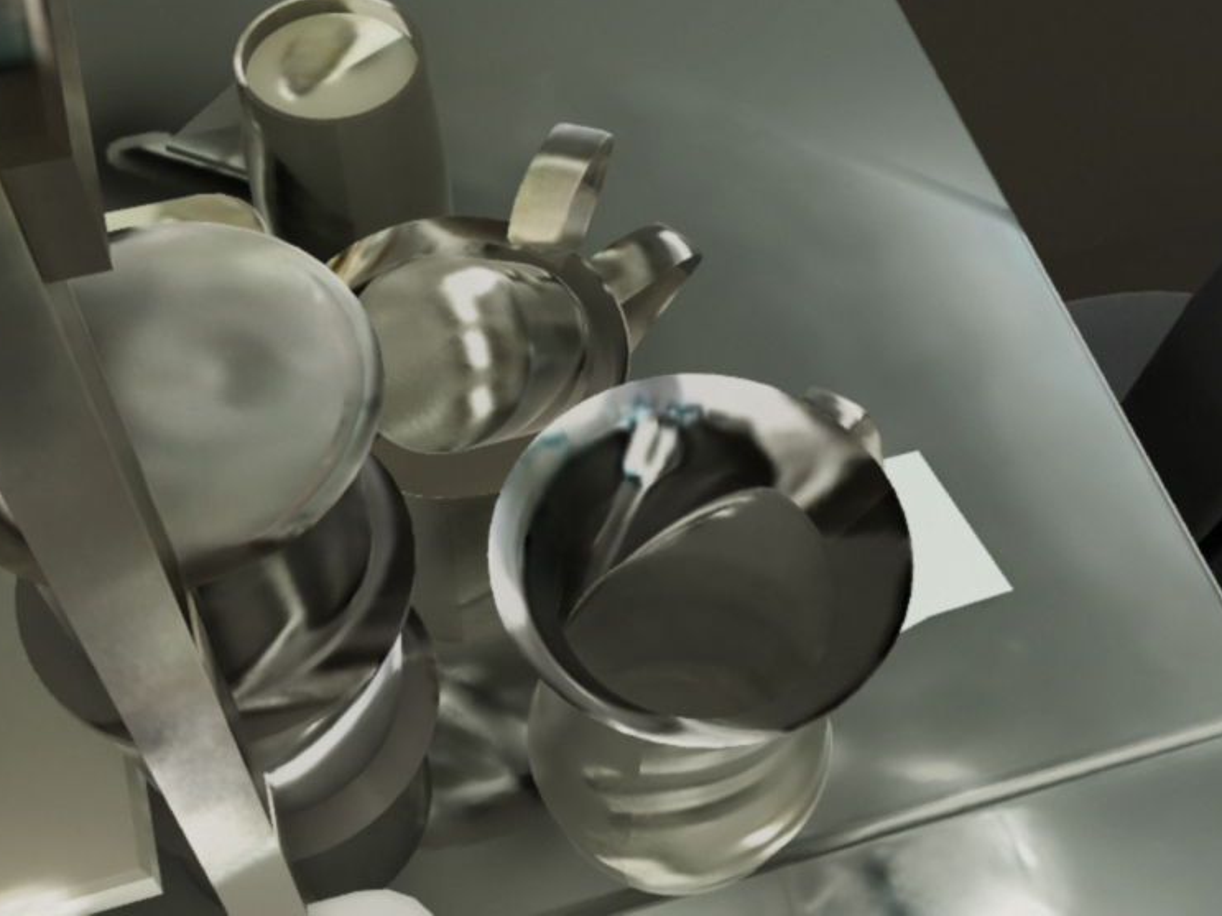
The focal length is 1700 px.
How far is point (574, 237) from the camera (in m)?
0.70
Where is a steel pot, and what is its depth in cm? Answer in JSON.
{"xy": [778, 576], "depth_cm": 63.2}
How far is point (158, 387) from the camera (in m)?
0.46
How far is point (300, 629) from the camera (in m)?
0.49
